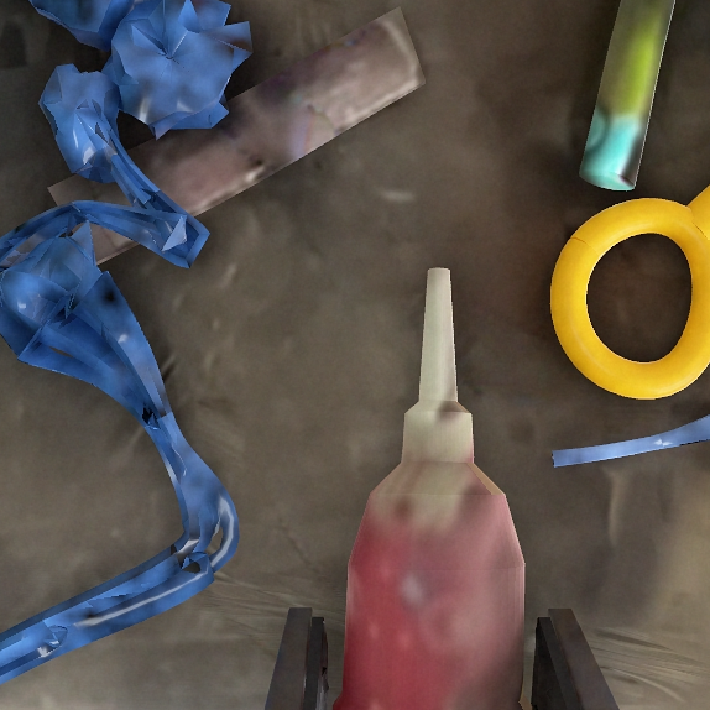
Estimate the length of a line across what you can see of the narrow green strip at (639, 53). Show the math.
True size ≈ 1.1 cm
Endpoints: (608, 46), (661, 58)
Apparent size = √((661 − 608)² + (58 − 46)²) = 54 px
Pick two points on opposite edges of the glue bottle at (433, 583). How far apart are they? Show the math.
True size ≈ 2.9 cm
Endpoints: (347, 583), (524, 583)
Apparent size = 524 − 347 = 177 px
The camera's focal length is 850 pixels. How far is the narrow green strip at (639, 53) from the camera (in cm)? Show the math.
Distance from the camera = focal length × true size / apparent size = 850 × 1.1 / 54 = 17.3 cm
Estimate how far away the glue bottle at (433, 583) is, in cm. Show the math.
Distance from the camera = focal length × true size / apparent size = 850 × 2.9 / 177 = 13.9 cm
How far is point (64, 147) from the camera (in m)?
0.166
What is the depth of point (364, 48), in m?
0.179
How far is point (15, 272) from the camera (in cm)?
16.3
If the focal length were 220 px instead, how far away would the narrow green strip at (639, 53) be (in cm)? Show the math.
Distance from the camera = focal length × true size / apparent size = 220 × 1.1 / 54 = 4.5 cm
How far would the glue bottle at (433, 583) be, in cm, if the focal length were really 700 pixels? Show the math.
Distance from the camera = focal length × true size / apparent size = 700 × 2.9 / 177 = 11.5 cm
